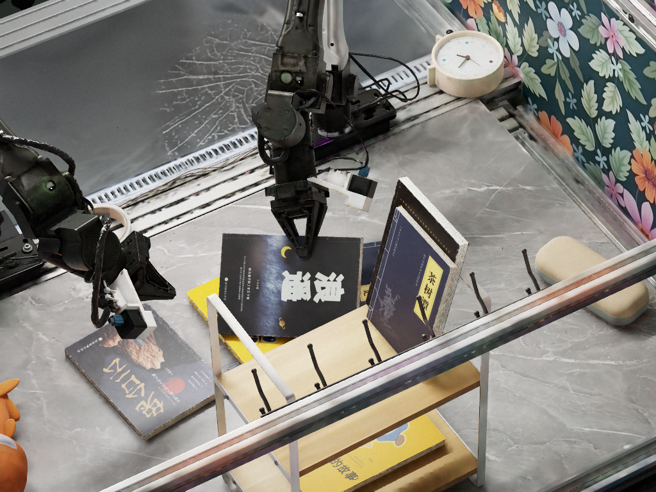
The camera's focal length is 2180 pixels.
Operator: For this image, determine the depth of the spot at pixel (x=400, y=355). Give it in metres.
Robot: The distance from the camera to the spot at pixel (x=400, y=355) is 2.59 m.
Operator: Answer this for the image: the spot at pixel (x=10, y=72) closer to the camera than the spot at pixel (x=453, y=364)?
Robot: No.
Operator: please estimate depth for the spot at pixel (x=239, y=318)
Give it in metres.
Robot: As far as I can tell, the spot at pixel (x=239, y=318) is 3.10 m from the camera.
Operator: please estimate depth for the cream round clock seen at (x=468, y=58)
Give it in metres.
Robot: The estimated depth of the cream round clock seen at (x=468, y=58) from the camera is 3.49 m.
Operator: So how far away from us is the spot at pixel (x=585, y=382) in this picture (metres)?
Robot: The image puts the spot at pixel (x=585, y=382) at a depth of 3.07 m.
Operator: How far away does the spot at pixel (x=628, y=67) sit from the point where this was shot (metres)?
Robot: Relative to the camera, the spot at pixel (x=628, y=67) sits at a depth of 3.18 m.
